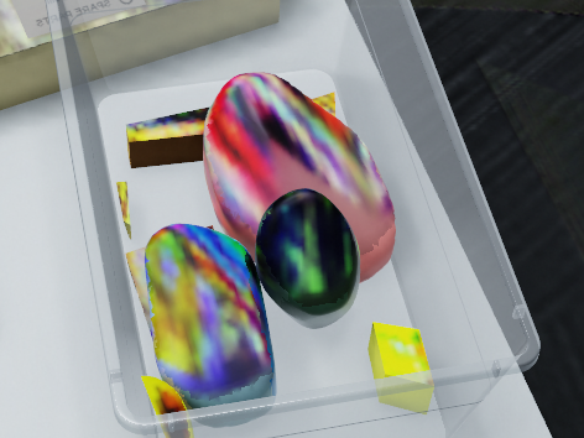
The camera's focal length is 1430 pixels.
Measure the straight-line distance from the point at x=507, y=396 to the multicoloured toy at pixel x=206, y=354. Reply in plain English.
My estimate is 17.2cm.
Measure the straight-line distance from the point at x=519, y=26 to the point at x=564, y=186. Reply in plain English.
My estimate is 29.0cm.
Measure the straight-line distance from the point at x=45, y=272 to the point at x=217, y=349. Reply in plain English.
My estimate is 13.8cm.
